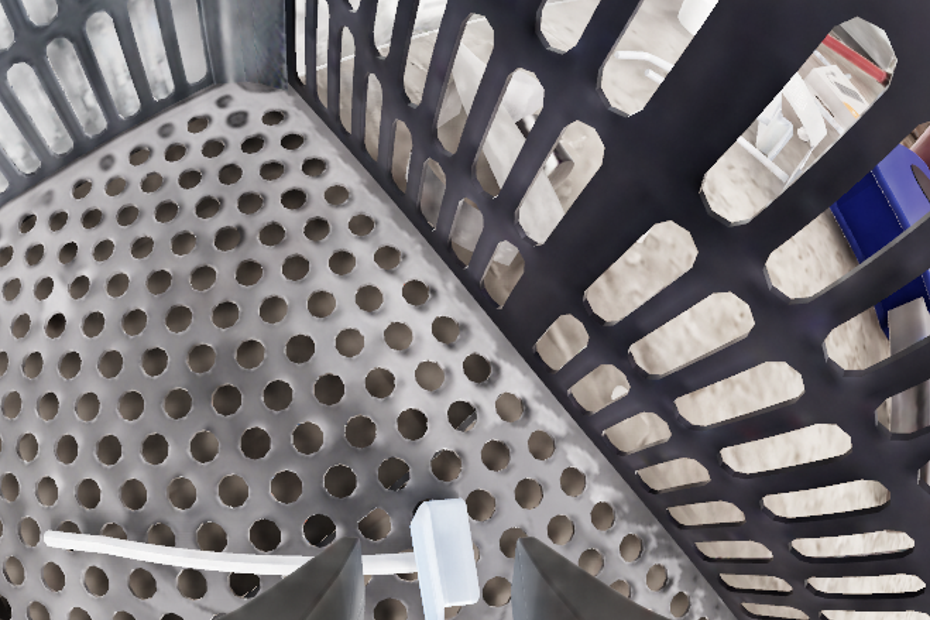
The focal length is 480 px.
- if the hand moves 0.2 meters straight ahead, does it still fall short of the black plastic crate at (247, 14)
Write 1 for yes and 0 for no.
- 0
- In this wrist-cam shot, is the black plastic crate at (247, 14) on the left or the right side of the fingers?
- Relative to the gripper, the black plastic crate at (247, 14) is on the left.
- Is the metal wall hook at (456, 579) beyond where the jaws end up after a 0.013 meters advance along their pointing direction? Write 1 for yes and 0 for no.
- 1
- how much do we shift the wrist sideways to center the fingers on the metal wall hook at (456, 579)
I need it in metres.
- In the left-right direction, the metal wall hook at (456, 579) is displaced from the claw by 0.005 meters to the right.
